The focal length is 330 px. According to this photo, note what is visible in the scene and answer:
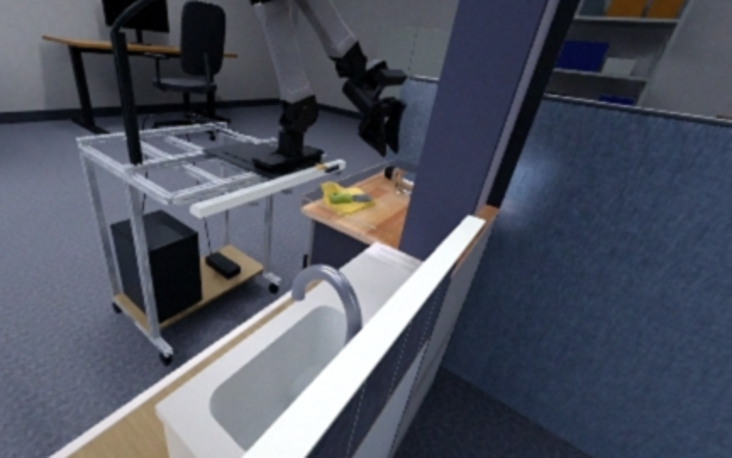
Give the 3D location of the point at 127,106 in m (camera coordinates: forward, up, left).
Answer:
(0.577, 0.250, 0.492)

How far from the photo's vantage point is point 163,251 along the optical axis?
2.694 ft

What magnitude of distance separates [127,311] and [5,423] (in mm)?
342

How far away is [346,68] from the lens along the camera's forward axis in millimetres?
758

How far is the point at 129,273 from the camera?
881 mm

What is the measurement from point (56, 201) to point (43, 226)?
0.29 metres

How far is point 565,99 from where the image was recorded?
72.9 centimetres

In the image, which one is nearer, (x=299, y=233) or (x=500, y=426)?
(x=500, y=426)

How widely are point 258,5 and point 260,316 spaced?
0.58 metres

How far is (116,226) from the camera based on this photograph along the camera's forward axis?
33.21 inches

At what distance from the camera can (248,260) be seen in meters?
1.26

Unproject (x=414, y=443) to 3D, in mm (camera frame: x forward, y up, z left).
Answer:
(896, -541, -97)

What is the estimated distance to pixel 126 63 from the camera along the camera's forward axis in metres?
0.55

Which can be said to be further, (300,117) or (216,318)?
(216,318)

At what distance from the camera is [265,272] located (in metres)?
1.22

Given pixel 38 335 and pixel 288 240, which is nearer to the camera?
pixel 38 335

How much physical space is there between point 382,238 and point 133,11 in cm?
60.2
